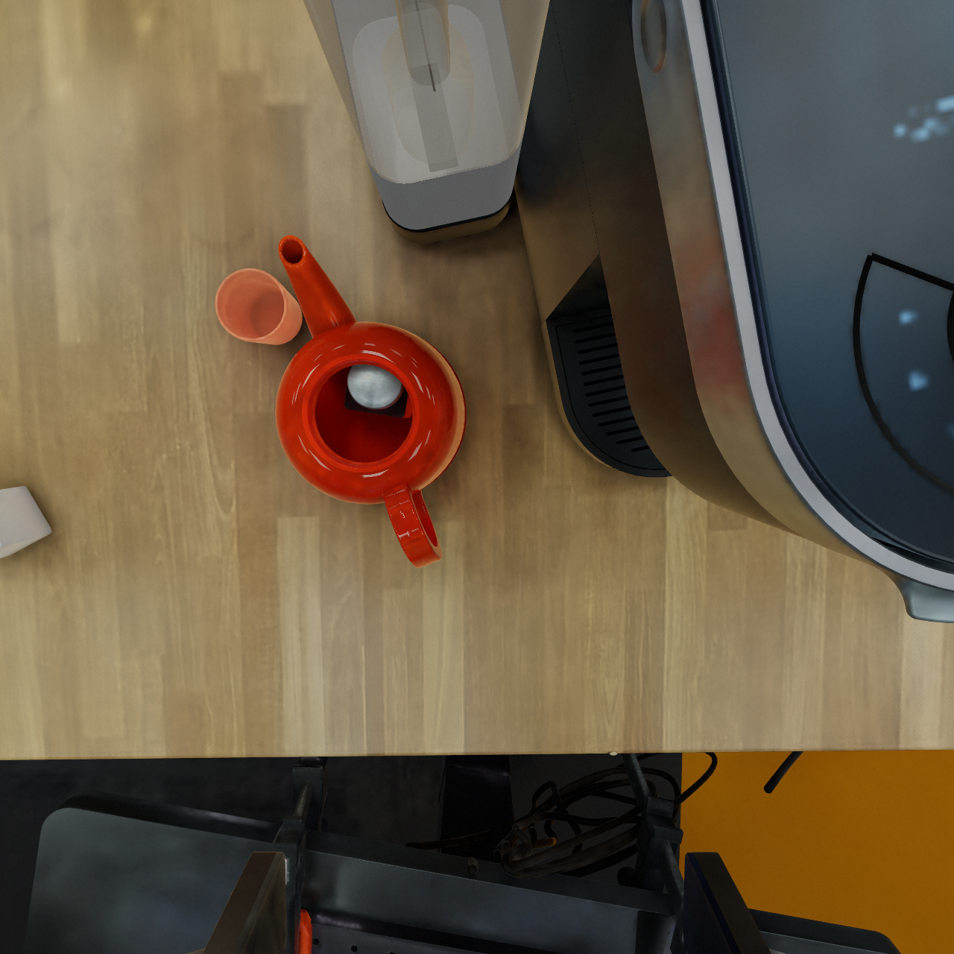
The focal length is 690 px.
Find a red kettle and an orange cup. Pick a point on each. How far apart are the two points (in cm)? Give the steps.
Red kettle: at (311, 419), depth ~ 36.7 cm
Orange cup: at (271, 310), depth ~ 43.5 cm
Offset across the image ~ 8.5 cm
Depth offset = 43.5 - 36.7 = 6.8 cm
Straight-line distance = sqrt(offset across the image**2 + depth offset**2) = sqrt(8.5**2 + 6.8**2) = 10.9 cm
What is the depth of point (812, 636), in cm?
46.2
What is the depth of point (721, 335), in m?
0.149
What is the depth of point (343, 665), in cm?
45.9
